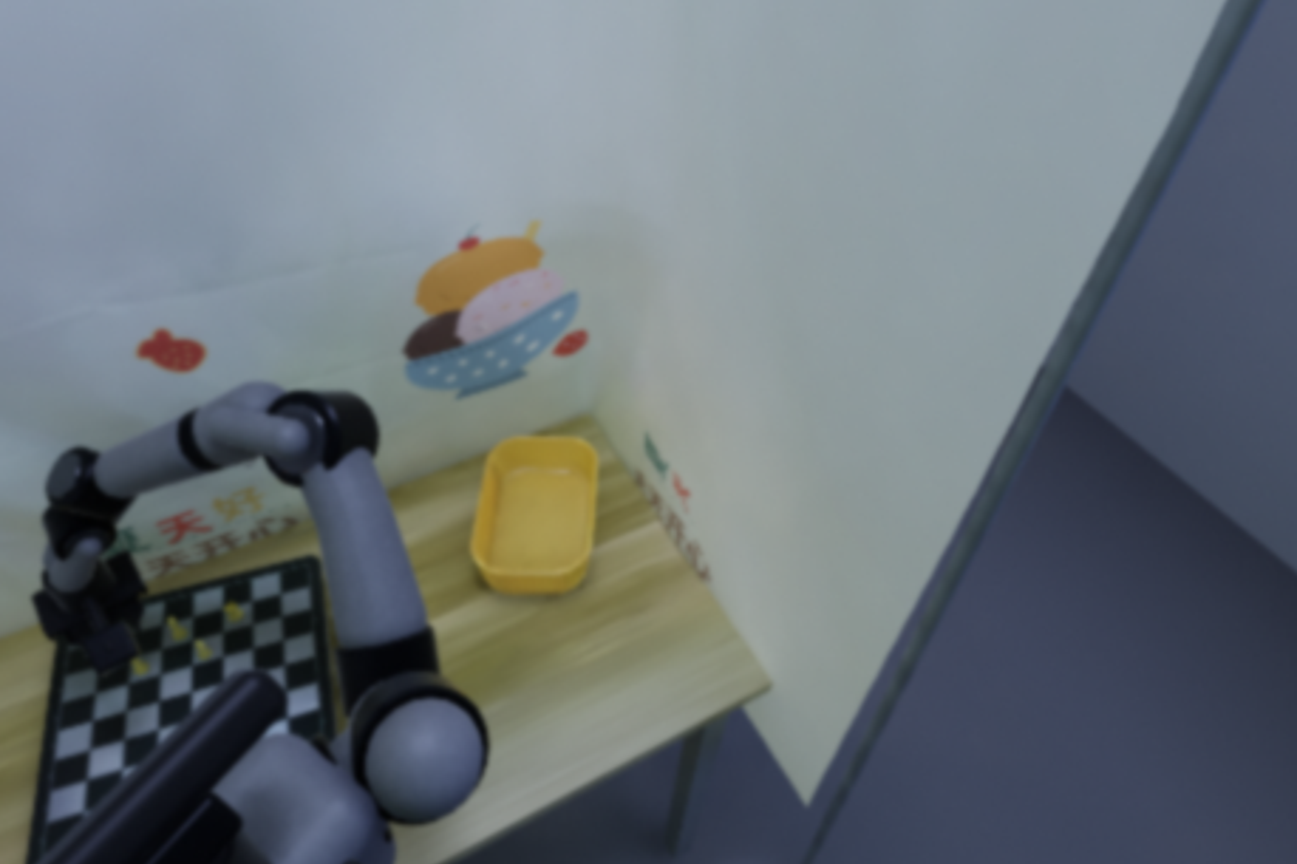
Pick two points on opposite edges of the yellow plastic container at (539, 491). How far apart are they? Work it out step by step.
True size ≈ 17.9 cm
Edges: (475, 510), (594, 519)
Size in pixels = √((594 − 475)² + (519 − 510)²) = 119 px
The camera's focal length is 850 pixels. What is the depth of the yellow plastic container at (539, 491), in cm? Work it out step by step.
Distance from the camera = focal length × true size / size in pixels = 850 × 17.9 / 119 = 127.9 cm
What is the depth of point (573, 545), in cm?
125.2
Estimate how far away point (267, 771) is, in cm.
57.7
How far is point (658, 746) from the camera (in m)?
1.058
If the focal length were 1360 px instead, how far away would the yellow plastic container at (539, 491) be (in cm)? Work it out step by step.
Distance from the camera = focal length × true size / size in pixels = 1360 × 17.9 / 119 = 204.6 cm
